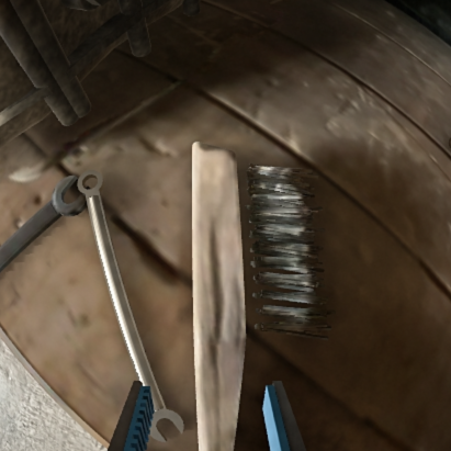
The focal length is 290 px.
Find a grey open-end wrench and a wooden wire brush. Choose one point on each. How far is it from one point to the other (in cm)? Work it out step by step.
Grey open-end wrench: at (46, 215), depth ≈ 16.6 cm
Wooden wire brush: at (222, 245), depth ≈ 14.3 cm
Offset across the image ≈ 11.2 cm
Depth offset = 16.6 − 14.3 = 2.3 cm
Total distance = √(offset across the image² + depth offset²) = √(11.2² + 2.3²) = 11.4 cm
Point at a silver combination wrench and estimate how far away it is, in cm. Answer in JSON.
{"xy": [117, 292], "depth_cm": 15.3}
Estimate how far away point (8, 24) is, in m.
0.086
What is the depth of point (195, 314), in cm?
13.6
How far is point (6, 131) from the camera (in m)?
0.151
